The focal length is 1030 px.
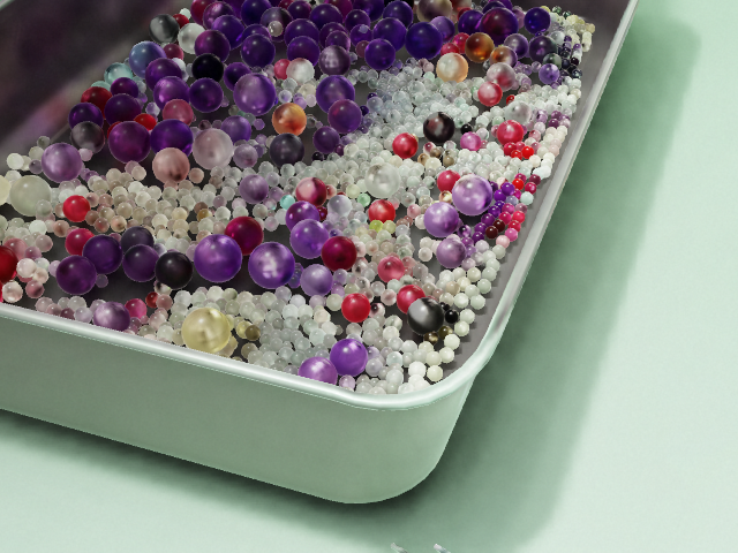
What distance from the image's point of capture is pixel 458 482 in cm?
22.9

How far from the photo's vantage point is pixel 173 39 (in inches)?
15.39

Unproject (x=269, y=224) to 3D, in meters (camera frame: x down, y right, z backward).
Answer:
(-0.015, -0.029, -0.299)

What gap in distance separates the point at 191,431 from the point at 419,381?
0.055 m

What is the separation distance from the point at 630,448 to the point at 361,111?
0.157 metres

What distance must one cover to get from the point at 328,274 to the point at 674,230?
0.099 metres

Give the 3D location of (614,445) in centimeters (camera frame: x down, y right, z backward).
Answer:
(3.8, 5.6, -23.4)

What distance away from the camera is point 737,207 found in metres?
0.296

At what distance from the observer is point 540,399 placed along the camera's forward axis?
0.808ft

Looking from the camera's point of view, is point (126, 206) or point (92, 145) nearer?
point (126, 206)

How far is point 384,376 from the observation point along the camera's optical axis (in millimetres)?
249

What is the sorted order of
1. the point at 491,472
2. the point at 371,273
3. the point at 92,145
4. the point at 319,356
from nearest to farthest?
1. the point at 491,472
2. the point at 319,356
3. the point at 371,273
4. the point at 92,145

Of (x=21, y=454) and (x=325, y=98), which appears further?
(x=325, y=98)

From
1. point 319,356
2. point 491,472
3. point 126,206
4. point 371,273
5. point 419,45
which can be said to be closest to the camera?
point 491,472

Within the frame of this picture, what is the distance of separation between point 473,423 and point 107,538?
87mm

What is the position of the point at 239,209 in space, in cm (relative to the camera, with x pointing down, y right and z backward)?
(-2.0, -3.8, -30.4)

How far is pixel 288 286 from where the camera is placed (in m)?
0.283

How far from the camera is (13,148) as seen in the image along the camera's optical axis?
33.6cm

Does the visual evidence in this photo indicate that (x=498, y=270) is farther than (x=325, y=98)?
No

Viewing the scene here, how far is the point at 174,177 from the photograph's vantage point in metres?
0.318

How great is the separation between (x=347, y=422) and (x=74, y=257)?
0.120m

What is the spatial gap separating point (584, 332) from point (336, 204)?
0.267ft

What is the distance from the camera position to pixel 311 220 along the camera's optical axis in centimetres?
28.5
